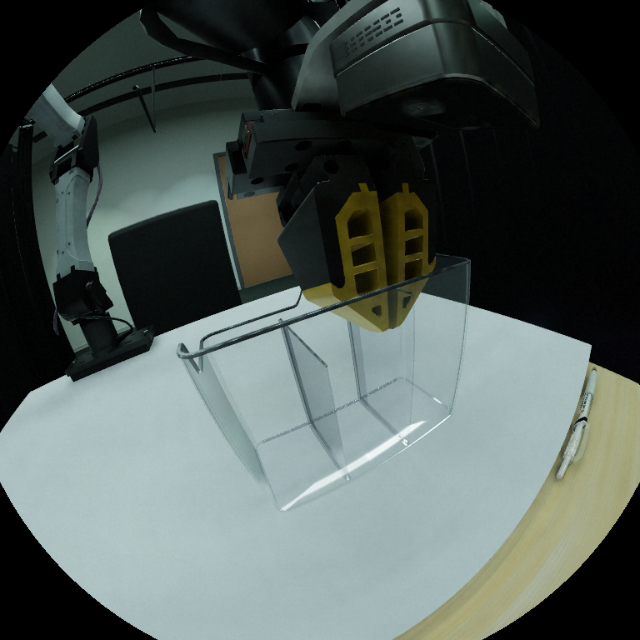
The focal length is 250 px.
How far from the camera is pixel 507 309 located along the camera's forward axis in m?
0.98

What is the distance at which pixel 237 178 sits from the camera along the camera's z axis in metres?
0.09

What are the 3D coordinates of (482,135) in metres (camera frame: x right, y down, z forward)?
(0.759, -0.860, 0.743)

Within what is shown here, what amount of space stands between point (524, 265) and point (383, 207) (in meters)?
1.18

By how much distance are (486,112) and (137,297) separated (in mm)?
975

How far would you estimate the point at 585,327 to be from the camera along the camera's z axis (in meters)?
0.60

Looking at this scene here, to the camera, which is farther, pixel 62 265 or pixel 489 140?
pixel 489 140

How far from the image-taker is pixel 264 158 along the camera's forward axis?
71 millimetres

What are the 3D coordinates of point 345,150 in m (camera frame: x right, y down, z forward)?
(0.010, -0.065, 0.079)

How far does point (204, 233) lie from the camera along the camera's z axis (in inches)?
30.69

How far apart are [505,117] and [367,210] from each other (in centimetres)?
5.8

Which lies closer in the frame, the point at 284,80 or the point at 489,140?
the point at 284,80

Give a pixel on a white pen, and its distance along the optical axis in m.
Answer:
(586, 402), 0.105 m

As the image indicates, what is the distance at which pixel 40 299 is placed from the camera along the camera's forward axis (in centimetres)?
72.2

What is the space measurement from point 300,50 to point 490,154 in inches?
48.22

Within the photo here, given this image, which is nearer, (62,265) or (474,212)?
(62,265)

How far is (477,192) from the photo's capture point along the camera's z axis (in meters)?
0.91

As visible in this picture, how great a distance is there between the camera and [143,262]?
0.70 m
